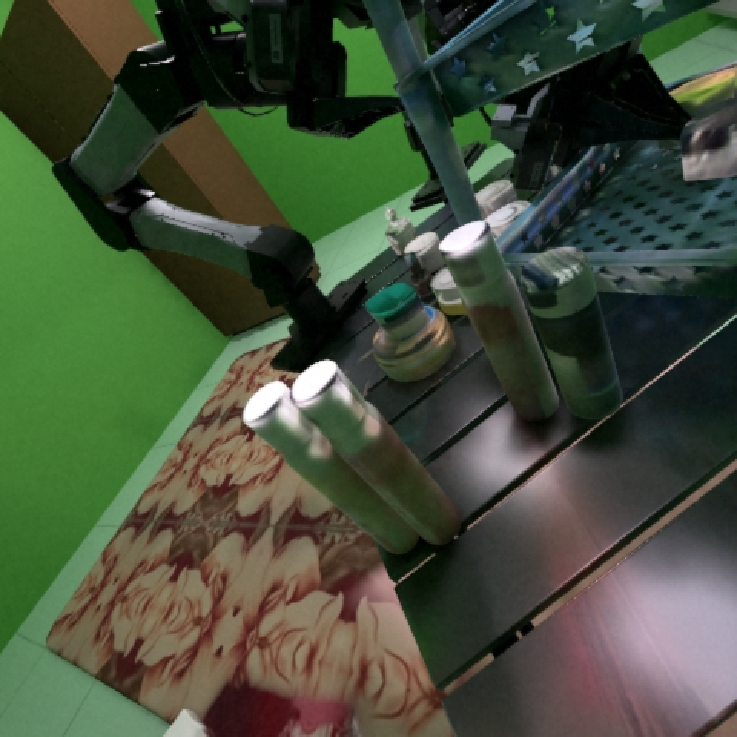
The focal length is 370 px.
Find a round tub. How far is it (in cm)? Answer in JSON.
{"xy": [399, 356], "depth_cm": 36.2}
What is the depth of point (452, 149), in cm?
26.2
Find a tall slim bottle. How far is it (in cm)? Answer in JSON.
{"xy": [416, 498], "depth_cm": 21.5}
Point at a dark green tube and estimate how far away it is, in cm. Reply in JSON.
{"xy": [590, 376], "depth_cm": 22.4}
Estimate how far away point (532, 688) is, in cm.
17.6
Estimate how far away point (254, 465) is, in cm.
134.0
